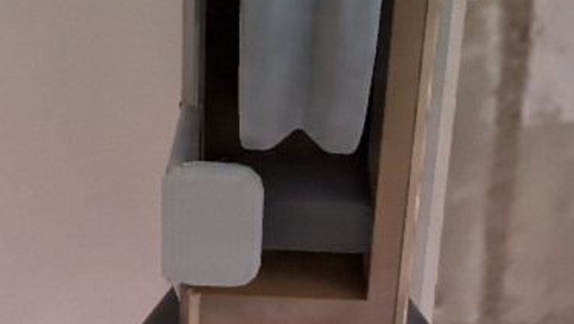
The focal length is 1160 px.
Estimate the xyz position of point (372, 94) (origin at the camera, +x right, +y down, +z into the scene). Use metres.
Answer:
(0.006, -0.005, 0.083)

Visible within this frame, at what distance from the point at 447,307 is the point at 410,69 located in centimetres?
29.9

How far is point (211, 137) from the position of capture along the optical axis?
85mm

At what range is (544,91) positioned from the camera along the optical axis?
1.083 feet

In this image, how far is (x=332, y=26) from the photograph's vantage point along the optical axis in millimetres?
62

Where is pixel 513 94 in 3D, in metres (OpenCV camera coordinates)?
(0.065, -0.019, 0.331)

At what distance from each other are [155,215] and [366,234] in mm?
187

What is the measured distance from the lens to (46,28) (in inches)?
9.53

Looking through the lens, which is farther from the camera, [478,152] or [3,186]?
[478,152]

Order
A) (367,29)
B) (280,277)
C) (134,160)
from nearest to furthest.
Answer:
(367,29), (280,277), (134,160)

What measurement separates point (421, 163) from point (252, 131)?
0.013m

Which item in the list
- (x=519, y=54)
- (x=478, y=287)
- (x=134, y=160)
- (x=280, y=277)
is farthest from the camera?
(x=478, y=287)

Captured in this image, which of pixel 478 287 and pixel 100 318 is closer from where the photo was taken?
pixel 100 318

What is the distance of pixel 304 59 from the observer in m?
0.064

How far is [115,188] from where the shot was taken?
259mm

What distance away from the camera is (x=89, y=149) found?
0.836 feet

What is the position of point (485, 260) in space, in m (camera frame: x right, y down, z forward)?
(0.061, 0.030, 0.356)

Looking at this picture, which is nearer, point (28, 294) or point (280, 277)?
point (280, 277)

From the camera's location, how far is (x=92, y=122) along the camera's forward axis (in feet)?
0.826

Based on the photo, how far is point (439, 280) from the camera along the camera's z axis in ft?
1.179

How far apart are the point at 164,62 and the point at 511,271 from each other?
157 mm

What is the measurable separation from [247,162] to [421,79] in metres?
0.016
